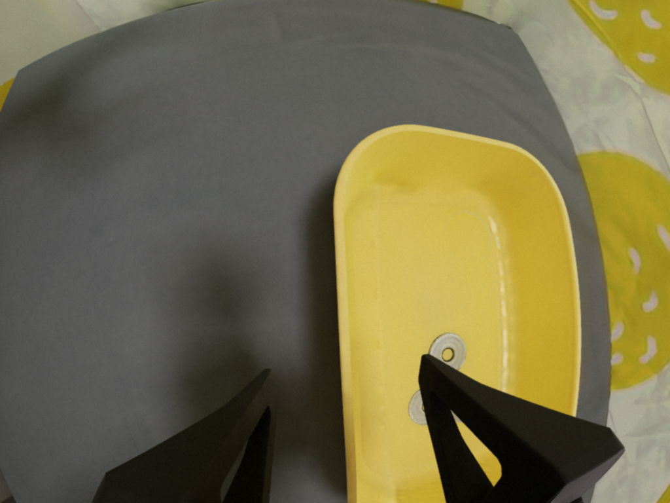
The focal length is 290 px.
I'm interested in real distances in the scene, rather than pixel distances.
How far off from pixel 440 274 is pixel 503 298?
0.210 feet

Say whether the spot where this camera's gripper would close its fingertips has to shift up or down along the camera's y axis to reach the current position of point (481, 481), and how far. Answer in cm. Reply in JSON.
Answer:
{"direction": "down", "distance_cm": 2.6}

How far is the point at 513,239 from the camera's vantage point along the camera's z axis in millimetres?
205

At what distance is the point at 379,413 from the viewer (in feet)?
0.58

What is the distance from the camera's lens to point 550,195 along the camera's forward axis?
0.17 metres

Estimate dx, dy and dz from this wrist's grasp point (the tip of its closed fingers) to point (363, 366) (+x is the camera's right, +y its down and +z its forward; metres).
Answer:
(0.014, 0.027, 0.076)

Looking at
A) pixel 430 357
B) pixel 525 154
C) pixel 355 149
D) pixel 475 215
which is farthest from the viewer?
pixel 475 215

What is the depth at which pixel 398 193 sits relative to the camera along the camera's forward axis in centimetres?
20.7

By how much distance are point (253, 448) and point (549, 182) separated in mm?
224

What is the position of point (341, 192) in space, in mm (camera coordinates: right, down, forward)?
(3, -26, 131)

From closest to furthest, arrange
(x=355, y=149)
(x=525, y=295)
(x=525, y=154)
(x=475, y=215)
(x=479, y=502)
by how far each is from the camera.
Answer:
(x=479, y=502), (x=355, y=149), (x=525, y=154), (x=525, y=295), (x=475, y=215)

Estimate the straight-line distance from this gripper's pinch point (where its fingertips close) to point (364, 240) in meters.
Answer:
0.11

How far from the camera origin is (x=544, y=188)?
0.17 metres

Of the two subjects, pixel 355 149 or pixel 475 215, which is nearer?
pixel 355 149

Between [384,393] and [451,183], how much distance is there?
155 millimetres

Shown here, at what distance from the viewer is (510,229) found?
208 mm

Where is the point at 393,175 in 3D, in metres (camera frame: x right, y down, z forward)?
(0.039, -0.051, 0.189)

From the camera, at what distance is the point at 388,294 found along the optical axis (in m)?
0.19

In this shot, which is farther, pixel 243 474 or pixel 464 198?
pixel 464 198

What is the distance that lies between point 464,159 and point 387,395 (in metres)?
0.16

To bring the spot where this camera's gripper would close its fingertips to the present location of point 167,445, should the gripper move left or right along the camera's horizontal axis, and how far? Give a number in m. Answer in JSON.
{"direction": "left", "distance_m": 0.042}

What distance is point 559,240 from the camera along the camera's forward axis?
0.16 m

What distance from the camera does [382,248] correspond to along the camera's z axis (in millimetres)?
199

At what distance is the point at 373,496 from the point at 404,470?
3.4 cm

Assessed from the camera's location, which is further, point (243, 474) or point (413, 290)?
point (413, 290)

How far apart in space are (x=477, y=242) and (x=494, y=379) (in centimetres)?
11.2

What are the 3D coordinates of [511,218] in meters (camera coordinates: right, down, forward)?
(0.140, -0.026, 0.204)
